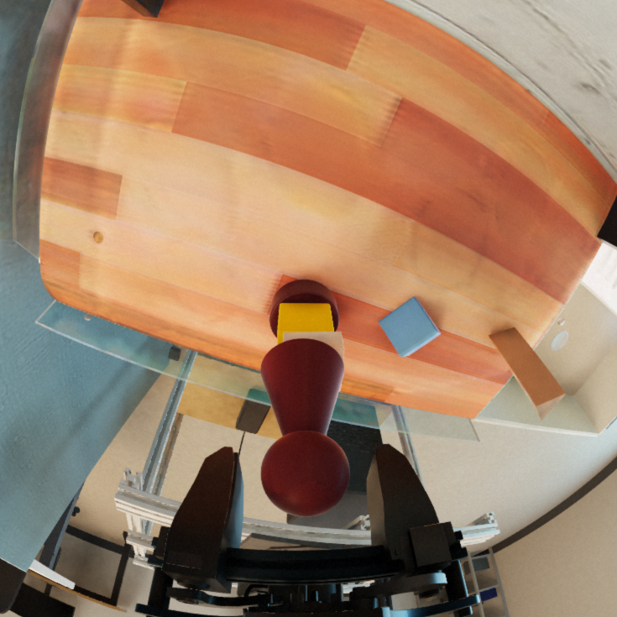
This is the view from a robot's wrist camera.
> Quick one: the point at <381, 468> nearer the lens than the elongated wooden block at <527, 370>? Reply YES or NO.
YES
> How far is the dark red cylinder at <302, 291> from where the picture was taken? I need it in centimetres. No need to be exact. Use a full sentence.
The distance from the camera to the dark red cylinder at <302, 291> is 18 cm.
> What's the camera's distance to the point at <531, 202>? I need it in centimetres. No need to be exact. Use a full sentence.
The distance from the camera to the point at <531, 202> is 17 cm.
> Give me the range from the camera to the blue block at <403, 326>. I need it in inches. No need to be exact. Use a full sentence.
The blue block at <403, 326> is at a depth of 8 in.
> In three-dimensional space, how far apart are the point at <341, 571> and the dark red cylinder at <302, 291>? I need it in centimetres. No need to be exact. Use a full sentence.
The point at <341, 571> and the dark red cylinder at <302, 291> are 14 cm apart.
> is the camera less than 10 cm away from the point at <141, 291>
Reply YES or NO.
NO
